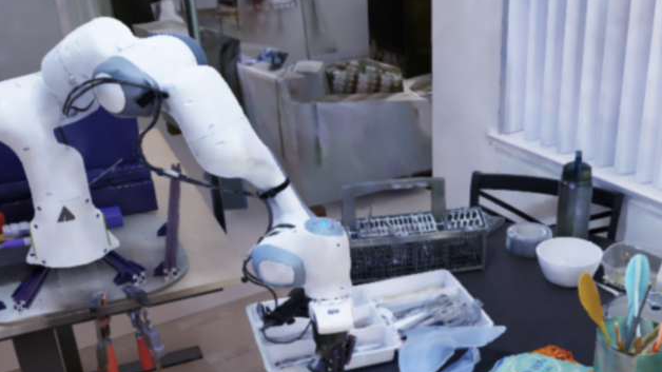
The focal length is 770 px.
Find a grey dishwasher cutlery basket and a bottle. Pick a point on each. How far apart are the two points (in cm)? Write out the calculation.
Grey dishwasher cutlery basket: pixel (444, 219), depth ≈ 197.2 cm
Bottle: pixel (580, 198), depth ≈ 198.4 cm
Offset in the image plane ≈ 35.4 cm
Depth offset = 198.4 - 197.2 = 1.2 cm
Straight-line distance = √(offset in the image plane² + depth offset²) = √(35.4² + 1.2²) = 35.4 cm
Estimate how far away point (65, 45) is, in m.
1.35
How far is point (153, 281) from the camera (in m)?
1.66
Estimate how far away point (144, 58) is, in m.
1.29
